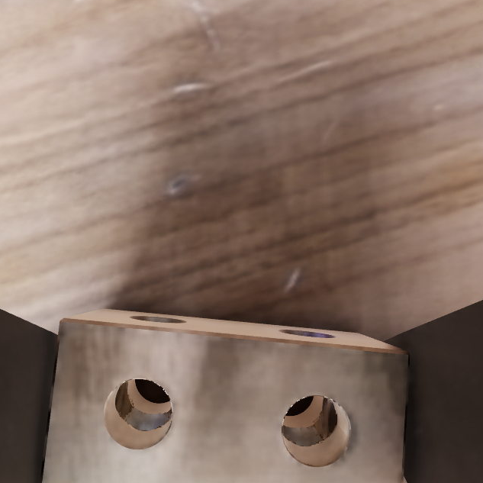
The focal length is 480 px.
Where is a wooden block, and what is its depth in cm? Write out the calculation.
Position in the image: (354, 413)
Opposite edges: (50, 398), (405, 433)
Apparent span = √((405 - 50)² + (433 - 398)²) = 357 px
Physical span ≈ 6.0 cm
Distance = focal length × physical span / apparent span = 480 × 6.0 / 357 = 8.1 cm
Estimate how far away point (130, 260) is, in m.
0.113
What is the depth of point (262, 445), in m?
0.080
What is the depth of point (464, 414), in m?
0.066
